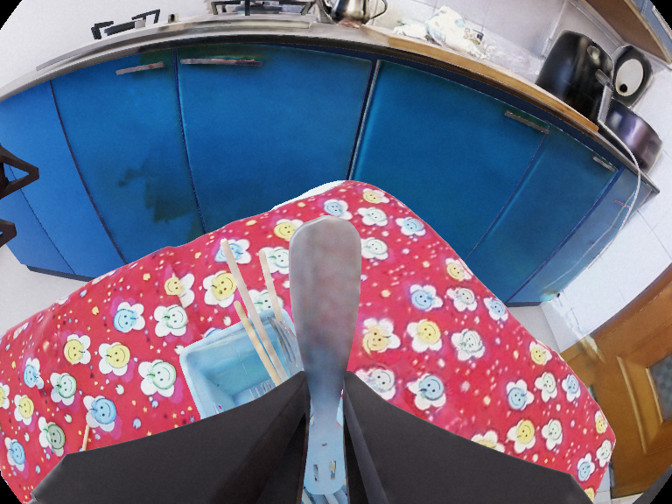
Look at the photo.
1. Which is nearer in depth, the grey utensil @ <337, 296> or the spot at pixel <35, 232>?
grey utensil @ <337, 296>
2. I want to know how far the spot at pixel <474, 251> is from the camera. Give it in inches. Leave out the unit.
33.6
3. the depth at the spot at pixel <154, 71> (inches)? Leave out the unit.
15.4
4. How far away does the white cloth @ <435, 32> sit from the point where this was shot (inches)? Leave out the unit.
16.7
5. how far away is the counter door @ <563, 173> from the camera in this shot
Give it in inches. Leave out the unit.
23.4
6. what's the real distance the counter door @ <563, 173> to the grey utensil @ <337, 296>
Give it in inches. Leave out the unit.
34.6
7. If I'm looking through this camera, how far away is the spot at pixel <590, 194> (inches)? Leave out the unit.
25.3
8. Range to the spot at pixel <543, 77> (inches)? Leave out the unit.
25.2
